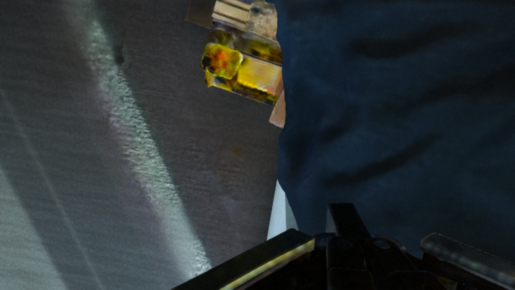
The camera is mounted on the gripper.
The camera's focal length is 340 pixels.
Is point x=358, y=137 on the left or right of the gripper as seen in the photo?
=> right
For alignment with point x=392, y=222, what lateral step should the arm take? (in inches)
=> right: 1.2 inches
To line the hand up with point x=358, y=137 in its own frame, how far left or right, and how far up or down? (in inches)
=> right: 0.4 inches, up: 1.6 inches
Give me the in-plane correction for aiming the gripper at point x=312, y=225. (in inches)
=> left: 0.4 inches, down: 0.4 inches
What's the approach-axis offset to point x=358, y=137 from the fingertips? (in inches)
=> 0.6 inches
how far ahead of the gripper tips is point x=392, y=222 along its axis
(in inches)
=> 0.7 inches
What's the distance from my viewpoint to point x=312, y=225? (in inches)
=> 7.3 inches
